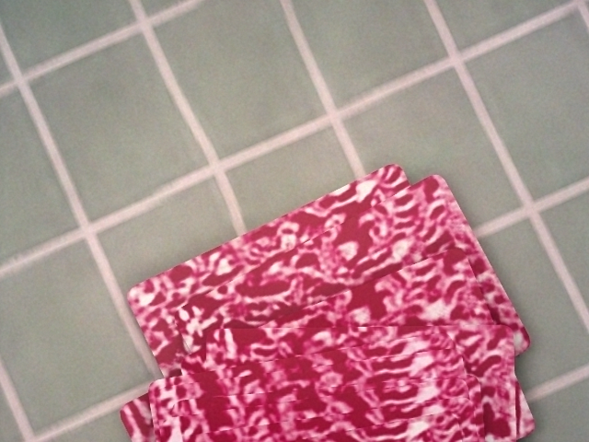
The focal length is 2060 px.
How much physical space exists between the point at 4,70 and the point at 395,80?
11.3 cm

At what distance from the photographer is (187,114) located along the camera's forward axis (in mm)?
591

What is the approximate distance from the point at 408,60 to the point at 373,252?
57 mm

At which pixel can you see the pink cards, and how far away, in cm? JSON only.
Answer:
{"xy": [260, 279], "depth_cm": 58.2}

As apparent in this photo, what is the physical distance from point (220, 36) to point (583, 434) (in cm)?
15.4

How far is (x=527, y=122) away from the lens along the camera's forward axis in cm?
59.0

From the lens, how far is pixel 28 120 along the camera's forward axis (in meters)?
0.591

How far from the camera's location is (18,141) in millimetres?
590

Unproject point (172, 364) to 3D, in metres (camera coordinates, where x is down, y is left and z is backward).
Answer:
(0.040, 0.034, -0.578)

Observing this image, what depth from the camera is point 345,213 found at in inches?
23.08

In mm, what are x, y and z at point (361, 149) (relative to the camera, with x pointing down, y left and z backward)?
(-20, -19, -591)

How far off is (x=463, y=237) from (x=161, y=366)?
9.3cm

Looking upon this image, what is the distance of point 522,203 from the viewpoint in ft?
1.932

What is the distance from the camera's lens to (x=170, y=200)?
588mm

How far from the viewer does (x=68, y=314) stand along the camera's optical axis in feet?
1.920
